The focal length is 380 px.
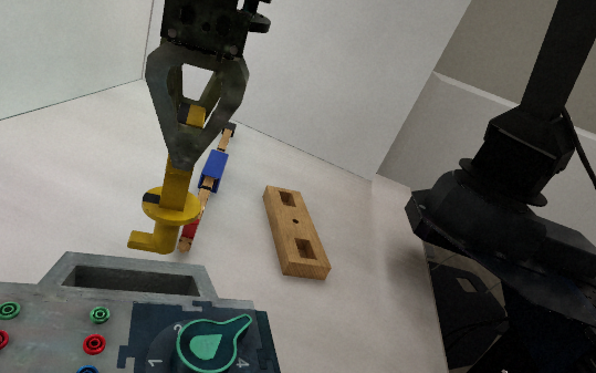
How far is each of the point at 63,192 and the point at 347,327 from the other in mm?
411

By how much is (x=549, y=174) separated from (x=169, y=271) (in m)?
0.482

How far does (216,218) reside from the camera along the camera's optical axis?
558 millimetres

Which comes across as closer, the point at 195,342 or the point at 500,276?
the point at 195,342

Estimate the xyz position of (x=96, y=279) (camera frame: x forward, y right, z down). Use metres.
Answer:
(0.300, -0.169, 0.078)

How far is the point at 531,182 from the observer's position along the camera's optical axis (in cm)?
52.4

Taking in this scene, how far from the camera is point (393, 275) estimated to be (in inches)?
23.93

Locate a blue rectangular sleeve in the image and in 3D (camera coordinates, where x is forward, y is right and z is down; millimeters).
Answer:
[217, 162], at (635, -141, -42)

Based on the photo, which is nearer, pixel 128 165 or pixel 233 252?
pixel 233 252

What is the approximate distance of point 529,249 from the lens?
1.798 feet

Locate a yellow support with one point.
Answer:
(176, 197)

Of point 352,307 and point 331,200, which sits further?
point 331,200

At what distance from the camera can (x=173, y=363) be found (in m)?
0.242

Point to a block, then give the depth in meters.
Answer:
(292,231), 0.556 meters

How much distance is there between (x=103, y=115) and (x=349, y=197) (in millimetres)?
518

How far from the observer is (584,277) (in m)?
0.598

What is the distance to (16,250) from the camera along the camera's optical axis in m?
0.376

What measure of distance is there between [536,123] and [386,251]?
0.952 feet

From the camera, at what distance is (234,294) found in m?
0.445

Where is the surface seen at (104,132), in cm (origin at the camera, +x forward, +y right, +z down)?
(64.8, -35.0, -9.8)
